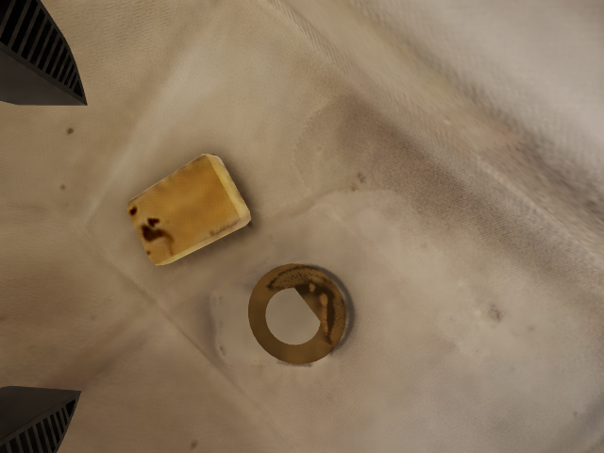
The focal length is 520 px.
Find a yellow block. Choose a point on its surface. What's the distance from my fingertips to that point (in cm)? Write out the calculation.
Where the fingertips would meet: at (76, 245), depth ≈ 17.9 cm
Yellow block: at (179, 197), depth ≈ 35.6 cm
Ahead = object depth - fingertip depth = 35.6 - 17.9 = 17.7 cm
Right of the fingertips ≈ -0.6 cm
Down from the fingertips ≈ -2.6 cm
Total distance = sqrt(ahead^2 + right^2 + down^2) = sqrt(17.7^2 + (-0.6)^2 + (-2.6)^2) = 17.9 cm
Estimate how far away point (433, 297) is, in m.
0.35
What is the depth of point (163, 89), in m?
0.39
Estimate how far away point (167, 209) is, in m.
0.36
